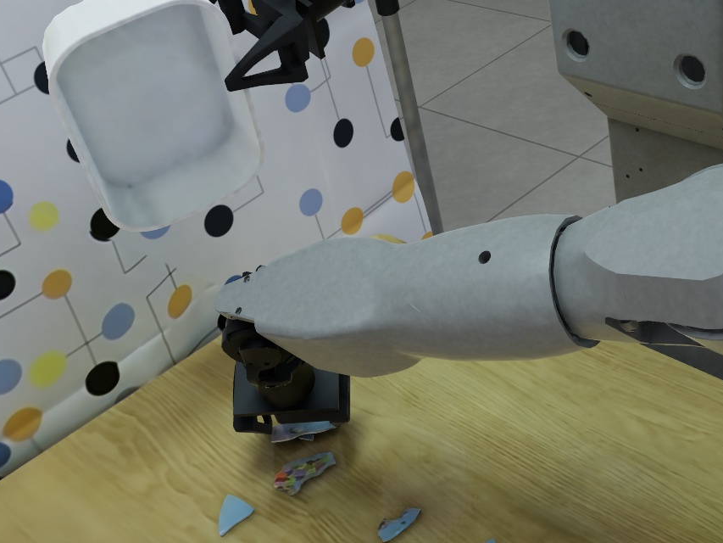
Work out how far point (721, 445) is from the camera's viewpoint.
Options: 108.2 cm | 174.6 cm
108.2 cm
How far back from the lens is the white storage bin near (143, 125)?
Options: 232.6 cm | 113.9 cm
113.9 cm
Between point (338, 540) and the white storage bin near (143, 125), how far is it?
Options: 24.1 cm | 44.0 cm
44.0 cm
What margin of depth does point (149, 200) have over point (719, 223)?
Options: 45.5 cm | 7.6 cm | 13.8 cm | 25.0 cm
45.5 cm
distance from camera to point (338, 540)?
Options: 182.7 cm | 108.7 cm
108.7 cm
